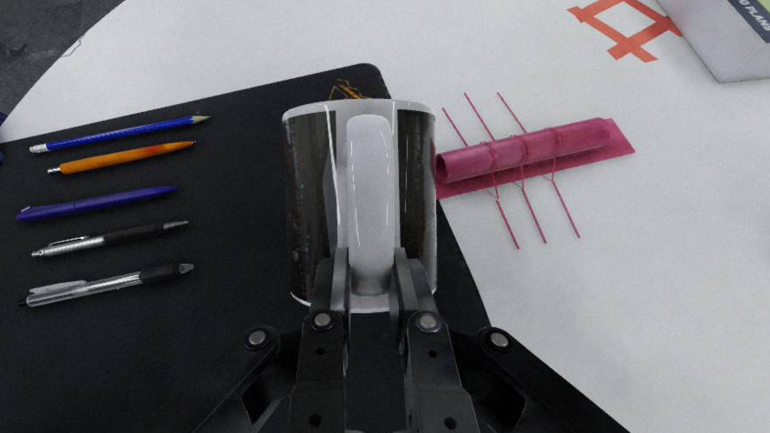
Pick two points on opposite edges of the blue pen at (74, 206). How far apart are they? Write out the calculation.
Real span ≈ 13.2 cm
Opposite edges: (16, 215), (169, 192)
Span in the image = √((169 − 16)² + (215 − 192)²) = 155 px
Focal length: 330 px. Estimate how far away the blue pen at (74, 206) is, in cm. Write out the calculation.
Depth = focal length × real span ÷ span in the image = 330 × 13.2 ÷ 155 = 28.1 cm
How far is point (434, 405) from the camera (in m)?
0.07
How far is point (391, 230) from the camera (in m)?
0.12
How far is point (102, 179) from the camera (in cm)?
31.5
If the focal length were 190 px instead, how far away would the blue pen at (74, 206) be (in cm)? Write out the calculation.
Depth = focal length × real span ÷ span in the image = 190 × 13.2 ÷ 155 = 16.2 cm
